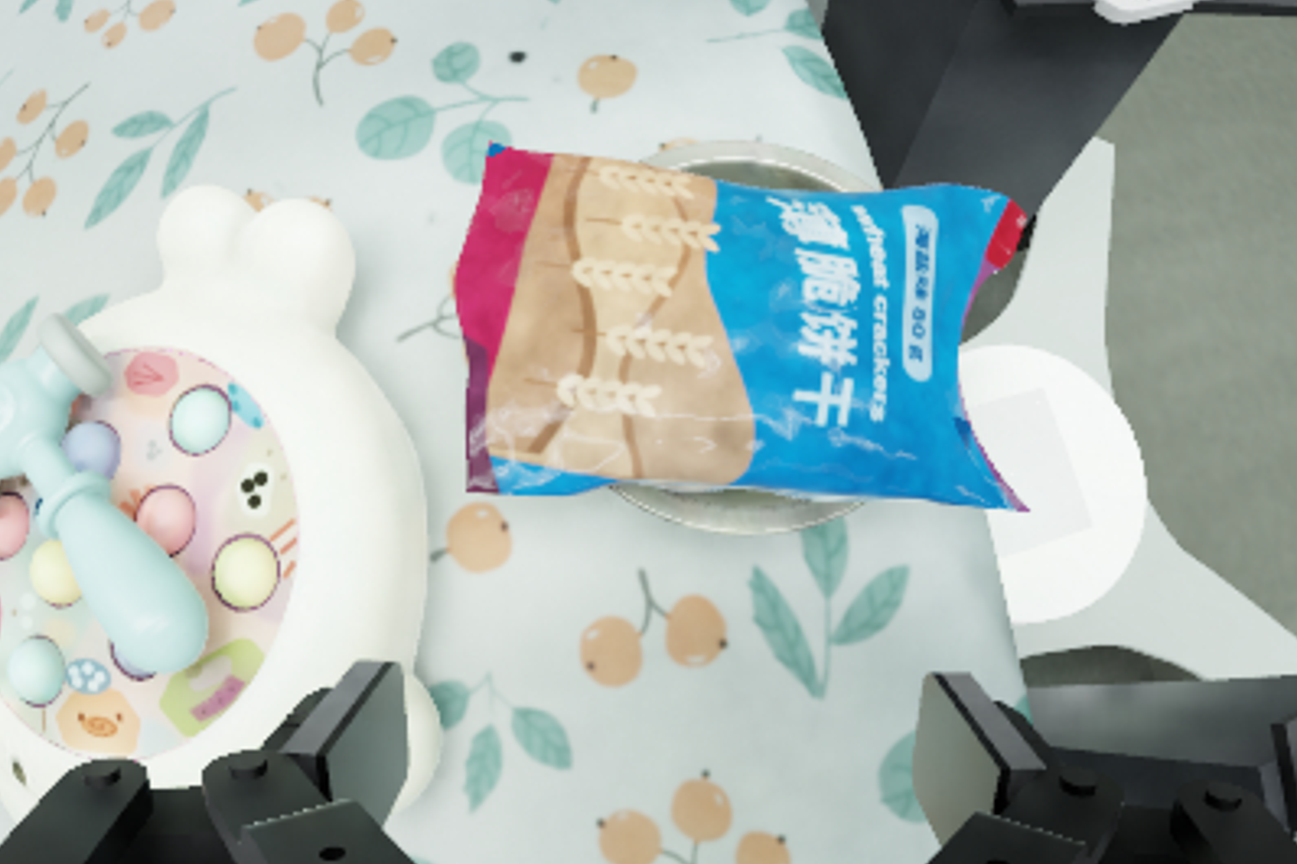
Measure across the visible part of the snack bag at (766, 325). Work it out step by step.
Real span ~ 15.1 cm
Opposite edges: (456, 316), (960, 332)
Span in pixels = sqrt((960 - 456)**2 + (332 - 316)**2) = 504 px
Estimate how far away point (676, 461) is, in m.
0.250
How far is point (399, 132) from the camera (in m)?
0.347
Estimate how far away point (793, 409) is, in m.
0.245
